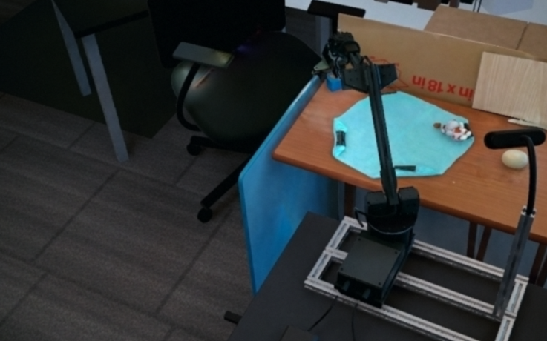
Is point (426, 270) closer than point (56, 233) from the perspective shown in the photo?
Yes

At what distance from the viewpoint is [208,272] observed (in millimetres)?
2208

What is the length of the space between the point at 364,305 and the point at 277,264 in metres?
0.206

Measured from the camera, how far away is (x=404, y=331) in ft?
4.098

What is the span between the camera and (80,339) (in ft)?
6.733

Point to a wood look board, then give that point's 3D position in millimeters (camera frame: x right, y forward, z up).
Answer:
(535, 98), at (600, 1557, 166)

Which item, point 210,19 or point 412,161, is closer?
point 412,161

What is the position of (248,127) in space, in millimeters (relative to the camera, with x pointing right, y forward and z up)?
(-76, 2038, 128)

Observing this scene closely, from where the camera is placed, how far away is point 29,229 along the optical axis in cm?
239.1

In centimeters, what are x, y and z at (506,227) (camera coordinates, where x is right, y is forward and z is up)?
(47.1, 137.5, -11.5)

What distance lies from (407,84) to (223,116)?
2.047 ft

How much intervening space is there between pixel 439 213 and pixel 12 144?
5.690 ft

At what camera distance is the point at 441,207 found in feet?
4.671

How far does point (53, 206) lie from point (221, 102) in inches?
31.29

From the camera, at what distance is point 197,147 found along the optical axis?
2583 millimetres

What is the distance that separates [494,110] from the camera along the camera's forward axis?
161.7 centimetres

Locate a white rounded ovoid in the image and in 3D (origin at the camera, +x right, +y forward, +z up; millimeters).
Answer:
[515, 159], at (521, 1465, 23)

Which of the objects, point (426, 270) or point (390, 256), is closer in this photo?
point (390, 256)

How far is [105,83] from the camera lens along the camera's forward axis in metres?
2.367
